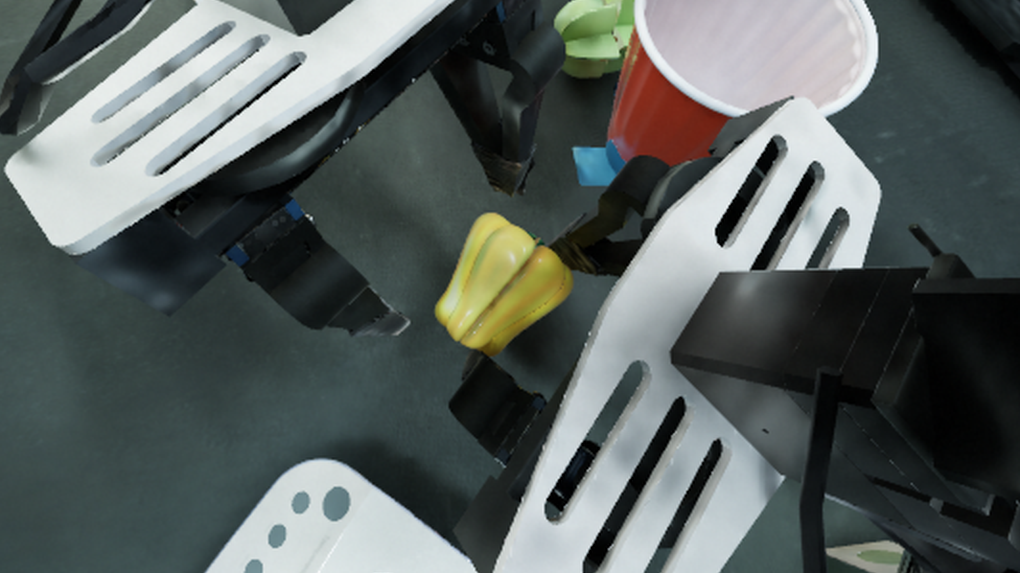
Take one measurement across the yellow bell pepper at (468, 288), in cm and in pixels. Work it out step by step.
True size ~ 5.3 cm
Opposite edges: (444, 325), (512, 224)
Size in pixels = sqrt((512 - 444)**2 + (325 - 224)**2) = 122 px
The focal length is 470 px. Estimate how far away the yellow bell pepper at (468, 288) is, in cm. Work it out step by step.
Depth = focal length * true size / size in pixels = 470 * 5.3 / 122 = 20.4 cm
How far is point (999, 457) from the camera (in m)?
0.062
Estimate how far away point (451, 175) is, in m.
0.291
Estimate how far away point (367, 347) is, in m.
0.254
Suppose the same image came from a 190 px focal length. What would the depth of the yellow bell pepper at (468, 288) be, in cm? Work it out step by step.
Depth = focal length * true size / size in pixels = 190 * 5.3 / 122 = 8.3 cm
